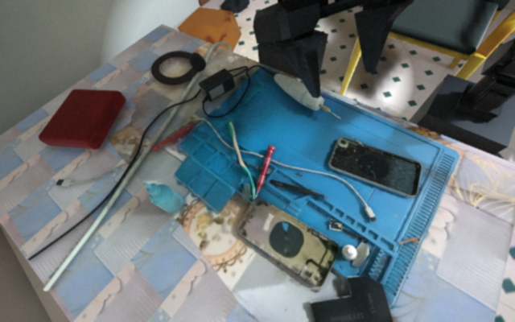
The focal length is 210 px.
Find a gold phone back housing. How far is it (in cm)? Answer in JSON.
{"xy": [317, 260], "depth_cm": 31.9}
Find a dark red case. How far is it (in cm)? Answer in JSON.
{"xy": [78, 119], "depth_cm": 45.8}
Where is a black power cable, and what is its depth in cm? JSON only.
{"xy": [205, 100], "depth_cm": 47.8}
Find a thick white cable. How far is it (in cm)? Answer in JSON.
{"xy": [49, 286], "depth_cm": 33.2}
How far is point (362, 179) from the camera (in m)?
0.372
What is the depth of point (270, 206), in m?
0.358
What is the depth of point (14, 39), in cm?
129.4
